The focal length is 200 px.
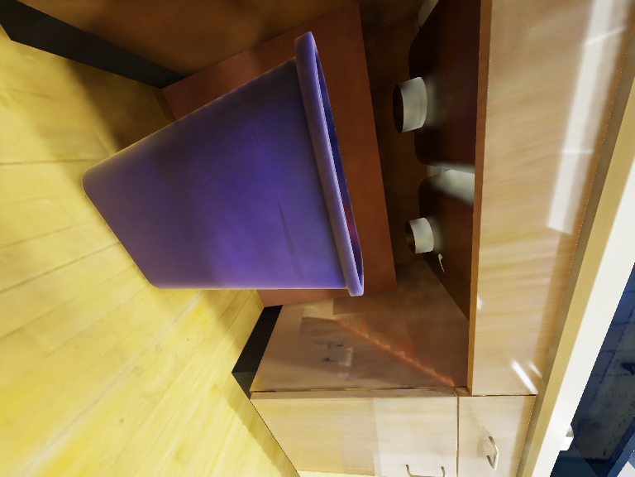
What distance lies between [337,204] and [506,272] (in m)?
0.306

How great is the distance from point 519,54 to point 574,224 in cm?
24.0

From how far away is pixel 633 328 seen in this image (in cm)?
78.3

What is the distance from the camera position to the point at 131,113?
0.516 meters

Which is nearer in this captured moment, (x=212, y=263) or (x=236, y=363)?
(x=212, y=263)

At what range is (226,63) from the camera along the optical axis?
574mm

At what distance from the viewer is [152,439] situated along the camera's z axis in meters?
0.428

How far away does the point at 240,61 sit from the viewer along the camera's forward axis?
56.8 centimetres

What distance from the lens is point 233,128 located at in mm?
259

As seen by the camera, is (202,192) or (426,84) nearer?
(202,192)

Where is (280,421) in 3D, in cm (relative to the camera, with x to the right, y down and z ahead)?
(-11.5, 57.0, 61.3)

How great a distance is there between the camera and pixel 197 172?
30.3 cm

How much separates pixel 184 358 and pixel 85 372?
205mm

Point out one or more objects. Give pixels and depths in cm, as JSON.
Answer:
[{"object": "light wood panel", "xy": [488, 417], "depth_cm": 48.0}, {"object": "purple bin", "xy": [183, 205], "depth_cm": 34.0}, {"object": "cabinet door", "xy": [367, 434], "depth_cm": 58.0}]

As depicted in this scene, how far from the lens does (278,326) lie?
0.813m

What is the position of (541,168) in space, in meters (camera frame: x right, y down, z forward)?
(0.291, -0.091, 0.256)

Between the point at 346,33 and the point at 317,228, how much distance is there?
0.572 meters
